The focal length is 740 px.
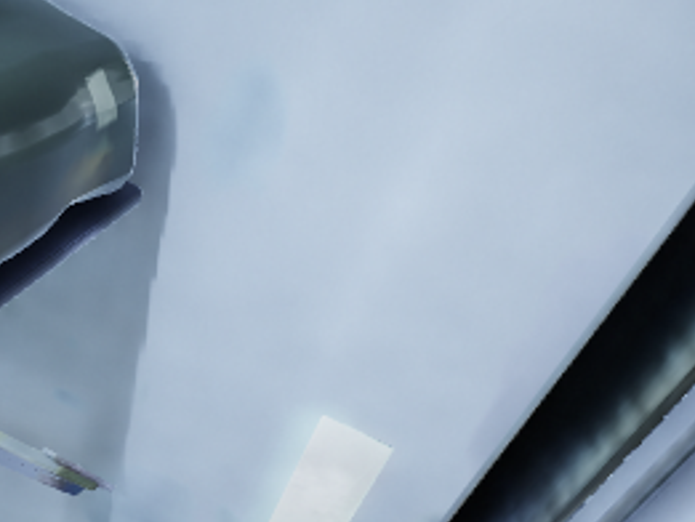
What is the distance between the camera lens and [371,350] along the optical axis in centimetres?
35.1

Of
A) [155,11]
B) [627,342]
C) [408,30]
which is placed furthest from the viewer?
[627,342]

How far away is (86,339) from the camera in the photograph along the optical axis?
1.333 ft

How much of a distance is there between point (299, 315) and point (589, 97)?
0.165 meters

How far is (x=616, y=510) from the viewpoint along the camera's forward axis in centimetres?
34.1

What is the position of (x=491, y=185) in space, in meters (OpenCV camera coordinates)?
(0.058, -0.029, 0.291)

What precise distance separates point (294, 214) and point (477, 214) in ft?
0.264

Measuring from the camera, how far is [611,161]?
0.271 m

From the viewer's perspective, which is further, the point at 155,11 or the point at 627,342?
the point at 627,342

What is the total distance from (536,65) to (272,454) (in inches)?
9.95

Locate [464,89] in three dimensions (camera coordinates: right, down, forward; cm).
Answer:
(4.5, -6.2, 27.7)

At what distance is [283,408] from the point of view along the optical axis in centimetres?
38.8

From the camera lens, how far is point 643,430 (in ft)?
1.047

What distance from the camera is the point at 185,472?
43.9 cm

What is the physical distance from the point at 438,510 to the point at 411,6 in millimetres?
258

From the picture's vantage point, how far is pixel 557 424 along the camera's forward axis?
364 mm

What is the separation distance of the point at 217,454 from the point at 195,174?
0.172 m

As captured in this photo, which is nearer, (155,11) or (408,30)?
(408,30)

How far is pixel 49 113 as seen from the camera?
239mm

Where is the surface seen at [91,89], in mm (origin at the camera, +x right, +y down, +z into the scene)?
(-81, -54, 261)

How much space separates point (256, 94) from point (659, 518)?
27.6cm

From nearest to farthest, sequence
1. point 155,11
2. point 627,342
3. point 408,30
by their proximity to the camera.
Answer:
point 408,30
point 155,11
point 627,342
